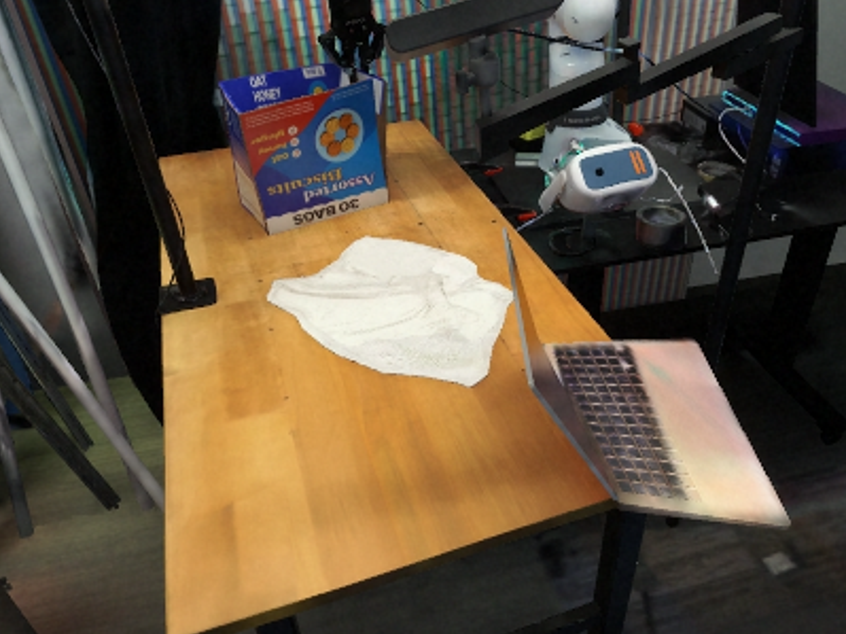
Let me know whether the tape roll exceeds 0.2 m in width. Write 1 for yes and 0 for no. 0
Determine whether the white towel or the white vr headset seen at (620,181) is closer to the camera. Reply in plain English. Comparing the white towel and the white vr headset seen at (620,181), the smaller distance from the camera belongs to the white towel.
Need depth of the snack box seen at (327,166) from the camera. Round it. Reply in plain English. From the lens, the snack box seen at (327,166) is about 1.2 m away.
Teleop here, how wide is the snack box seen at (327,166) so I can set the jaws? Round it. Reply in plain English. To fit around the snack box seen at (327,166), the fingers should spread 0.3 m.
